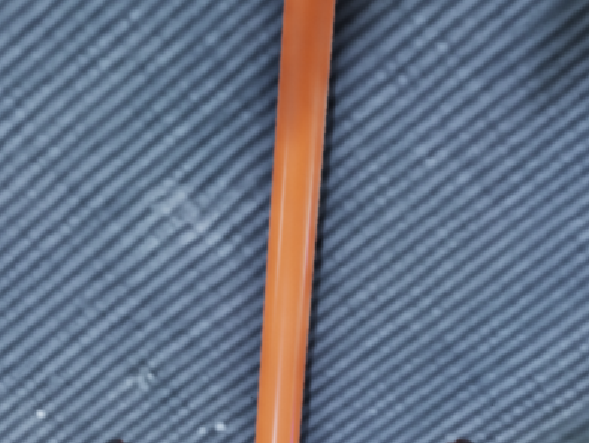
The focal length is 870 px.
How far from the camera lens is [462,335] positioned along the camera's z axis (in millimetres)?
166

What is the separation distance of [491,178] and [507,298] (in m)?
0.023

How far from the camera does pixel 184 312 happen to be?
16.3 cm

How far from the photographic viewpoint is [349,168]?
156mm

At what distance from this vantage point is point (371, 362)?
16.7cm

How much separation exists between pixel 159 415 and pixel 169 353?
13mm

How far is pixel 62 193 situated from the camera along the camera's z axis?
0.513 feet

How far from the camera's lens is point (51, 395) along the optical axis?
16.8cm

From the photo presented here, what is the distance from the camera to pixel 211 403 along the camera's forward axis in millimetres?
169

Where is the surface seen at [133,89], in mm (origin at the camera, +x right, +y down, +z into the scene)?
(-28, -23, 151)

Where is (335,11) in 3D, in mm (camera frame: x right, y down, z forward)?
(7, -36, 149)

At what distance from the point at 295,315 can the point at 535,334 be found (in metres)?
0.047

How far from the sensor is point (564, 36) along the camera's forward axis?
5.94 inches

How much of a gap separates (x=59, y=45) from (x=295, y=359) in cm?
6.9

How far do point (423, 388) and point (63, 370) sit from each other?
0.228 ft

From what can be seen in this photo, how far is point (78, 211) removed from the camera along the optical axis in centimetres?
15.7

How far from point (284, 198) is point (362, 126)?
0.064 feet

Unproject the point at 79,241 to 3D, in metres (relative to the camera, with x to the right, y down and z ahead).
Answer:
(-0.039, 0.004, 0.159)
